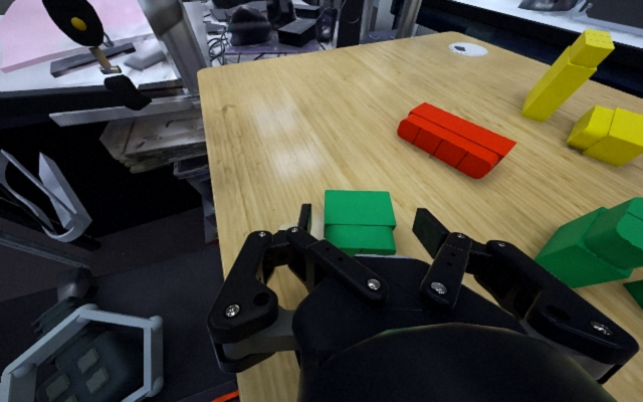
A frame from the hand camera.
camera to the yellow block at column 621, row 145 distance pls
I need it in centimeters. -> 24.0 centimeters.
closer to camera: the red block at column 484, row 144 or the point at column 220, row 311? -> The point at column 220, row 311.
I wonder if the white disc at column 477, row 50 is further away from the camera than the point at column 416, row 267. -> Yes.
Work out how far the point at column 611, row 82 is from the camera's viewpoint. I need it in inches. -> 18.1 inches.
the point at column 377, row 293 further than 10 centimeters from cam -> No.
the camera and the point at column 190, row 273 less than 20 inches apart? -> Yes.
